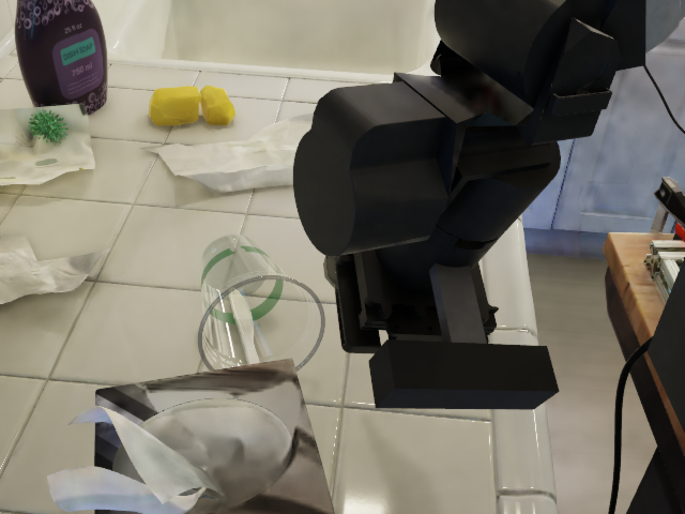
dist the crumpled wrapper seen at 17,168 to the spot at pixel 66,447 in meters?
0.364 m.
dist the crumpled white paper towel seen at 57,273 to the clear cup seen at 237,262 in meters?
0.184 m.
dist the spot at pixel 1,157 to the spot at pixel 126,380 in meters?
0.346 m.
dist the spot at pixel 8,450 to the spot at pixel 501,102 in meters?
0.413 m.
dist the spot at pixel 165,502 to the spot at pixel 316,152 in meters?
0.163 m.
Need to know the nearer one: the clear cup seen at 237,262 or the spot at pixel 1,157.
The clear cup seen at 237,262.
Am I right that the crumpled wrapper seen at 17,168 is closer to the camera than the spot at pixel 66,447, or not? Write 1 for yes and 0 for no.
0
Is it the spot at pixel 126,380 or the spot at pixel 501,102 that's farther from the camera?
The spot at pixel 126,380.
